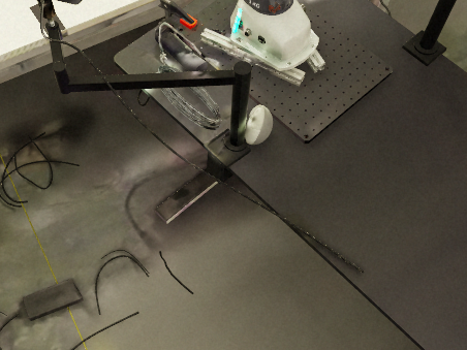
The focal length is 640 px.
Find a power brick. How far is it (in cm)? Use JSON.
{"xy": [40, 307], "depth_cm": 213.9}
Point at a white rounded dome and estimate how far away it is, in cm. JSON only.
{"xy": [263, 121], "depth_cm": 140.5}
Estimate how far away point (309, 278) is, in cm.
221.0
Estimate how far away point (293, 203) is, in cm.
141.8
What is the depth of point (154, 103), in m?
2.50
